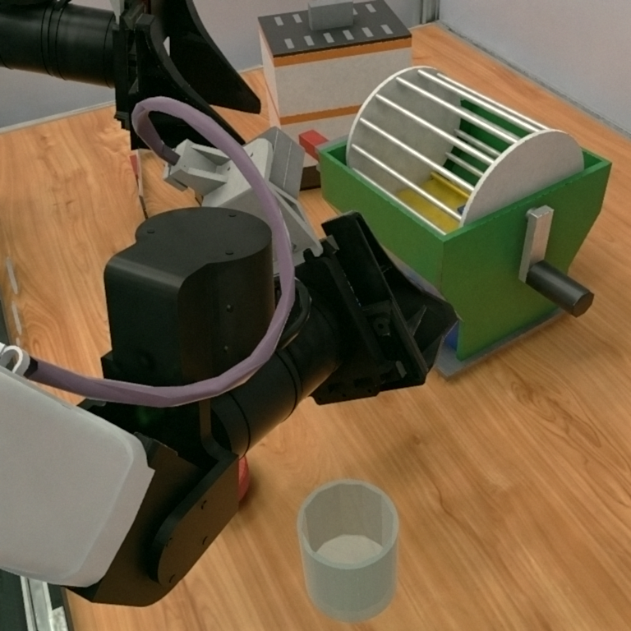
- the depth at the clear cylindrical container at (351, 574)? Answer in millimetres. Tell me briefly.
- Depth: 405 mm.
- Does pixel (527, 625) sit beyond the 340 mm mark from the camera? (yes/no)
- Yes.
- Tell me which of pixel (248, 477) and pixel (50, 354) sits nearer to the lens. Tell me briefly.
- Closer: pixel (248, 477)
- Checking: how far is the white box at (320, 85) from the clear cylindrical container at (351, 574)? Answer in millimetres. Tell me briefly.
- Estimated: 497 mm.
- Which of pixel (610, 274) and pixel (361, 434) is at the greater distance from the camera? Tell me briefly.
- Farther: pixel (610, 274)
